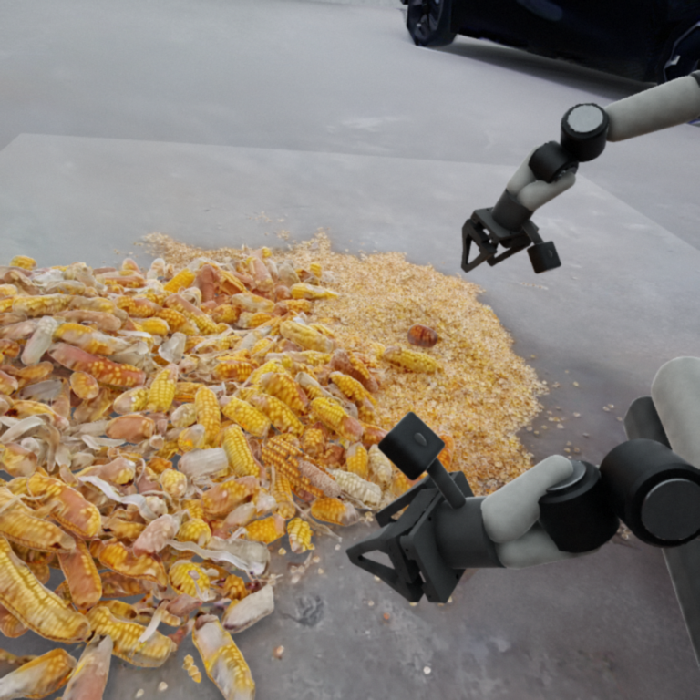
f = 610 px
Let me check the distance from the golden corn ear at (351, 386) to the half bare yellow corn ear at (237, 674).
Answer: About 16.8 inches.
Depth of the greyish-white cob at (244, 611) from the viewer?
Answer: About 24.5 inches.
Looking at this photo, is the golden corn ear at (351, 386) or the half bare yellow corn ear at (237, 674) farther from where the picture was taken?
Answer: The golden corn ear.
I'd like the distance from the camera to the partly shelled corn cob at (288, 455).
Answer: About 30.0 inches.
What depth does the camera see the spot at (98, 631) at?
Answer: About 23.2 inches.
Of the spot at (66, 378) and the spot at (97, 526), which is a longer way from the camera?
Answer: The spot at (66, 378).
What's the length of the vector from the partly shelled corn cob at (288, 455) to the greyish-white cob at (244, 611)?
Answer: About 7.7 inches.
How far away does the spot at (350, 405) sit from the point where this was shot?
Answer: About 34.6 inches.
